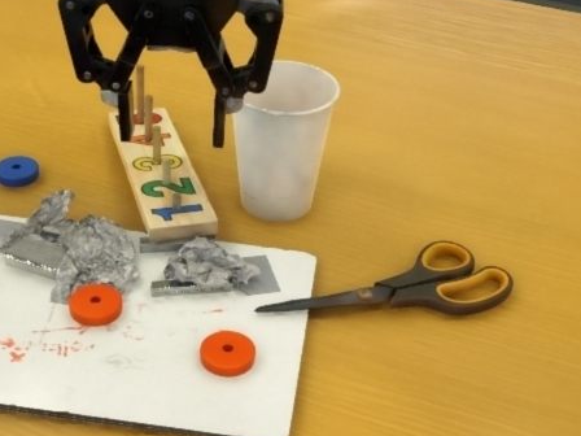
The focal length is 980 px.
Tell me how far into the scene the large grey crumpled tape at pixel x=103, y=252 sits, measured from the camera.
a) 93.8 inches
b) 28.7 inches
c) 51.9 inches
b)
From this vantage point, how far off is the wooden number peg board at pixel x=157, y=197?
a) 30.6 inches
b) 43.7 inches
a)
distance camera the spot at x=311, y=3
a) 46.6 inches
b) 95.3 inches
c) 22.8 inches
a)
